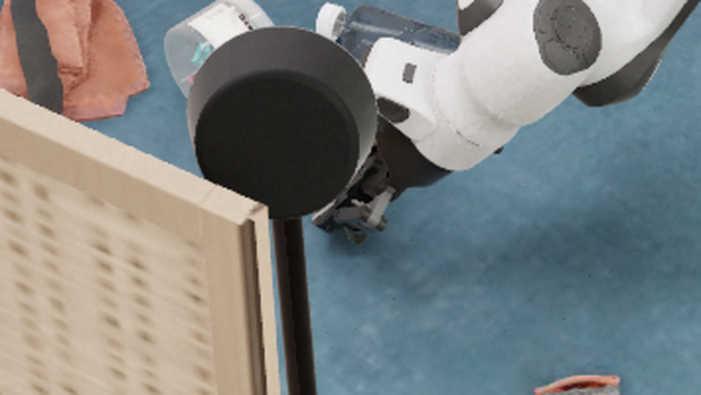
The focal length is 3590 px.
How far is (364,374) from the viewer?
120.66 inches

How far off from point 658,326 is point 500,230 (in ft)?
0.569

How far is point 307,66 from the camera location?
196.7 centimetres

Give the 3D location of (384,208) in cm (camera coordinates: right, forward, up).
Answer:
(2.9, 304.9, -0.9)

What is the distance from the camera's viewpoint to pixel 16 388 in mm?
2202

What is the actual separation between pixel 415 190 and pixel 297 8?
248 mm

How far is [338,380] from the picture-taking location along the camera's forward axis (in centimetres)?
306.1

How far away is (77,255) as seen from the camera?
2052 mm

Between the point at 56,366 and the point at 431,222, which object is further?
the point at 431,222

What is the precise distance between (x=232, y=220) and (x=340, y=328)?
118.5cm

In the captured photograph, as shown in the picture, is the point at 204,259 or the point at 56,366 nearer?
the point at 204,259

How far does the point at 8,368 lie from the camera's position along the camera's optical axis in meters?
2.190

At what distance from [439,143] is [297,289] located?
0.901m

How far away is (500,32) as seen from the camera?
2915 mm

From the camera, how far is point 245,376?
202.2 centimetres

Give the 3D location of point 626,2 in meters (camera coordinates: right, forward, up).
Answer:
(0.232, 3.010, 0.164)
